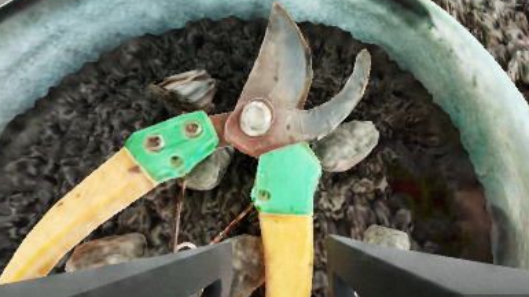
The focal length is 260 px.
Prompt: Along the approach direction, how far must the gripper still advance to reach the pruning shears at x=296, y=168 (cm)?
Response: Approximately 1.3 cm.

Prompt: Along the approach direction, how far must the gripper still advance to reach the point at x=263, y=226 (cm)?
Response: Approximately 0.6 cm.

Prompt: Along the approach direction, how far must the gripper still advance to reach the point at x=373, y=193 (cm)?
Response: Approximately 4.0 cm.

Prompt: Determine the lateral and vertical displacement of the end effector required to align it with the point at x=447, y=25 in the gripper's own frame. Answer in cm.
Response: Right 6.5 cm, up 8.6 cm.

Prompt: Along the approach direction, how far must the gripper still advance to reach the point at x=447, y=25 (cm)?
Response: Approximately 1.9 cm.

